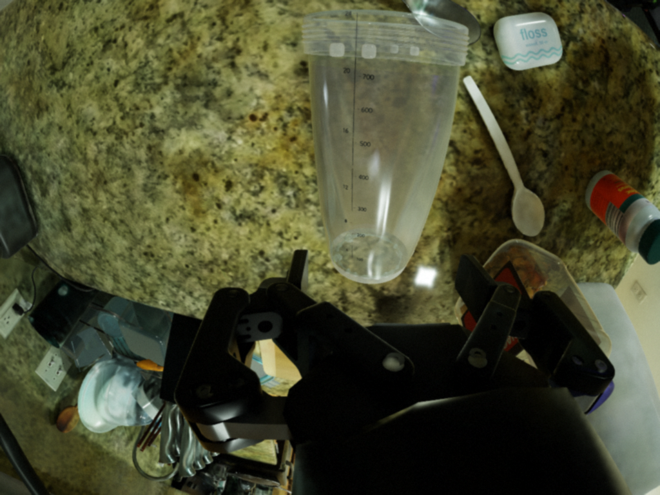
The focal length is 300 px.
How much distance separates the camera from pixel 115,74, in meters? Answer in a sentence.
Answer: I'd say 0.206 metres.
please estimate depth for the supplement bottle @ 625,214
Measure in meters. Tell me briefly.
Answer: About 0.170 metres from the camera.
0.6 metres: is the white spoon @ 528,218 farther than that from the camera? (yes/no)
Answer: no
